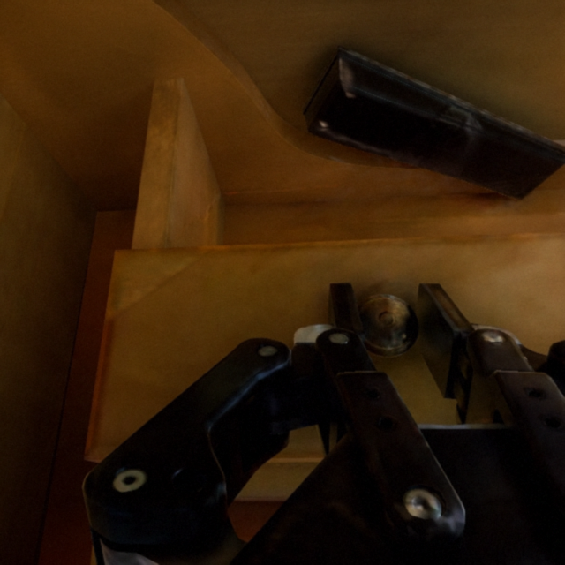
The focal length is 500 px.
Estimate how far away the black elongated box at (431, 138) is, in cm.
31.6
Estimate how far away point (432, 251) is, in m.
0.191
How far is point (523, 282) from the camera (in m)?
0.183
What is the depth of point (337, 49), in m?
0.294
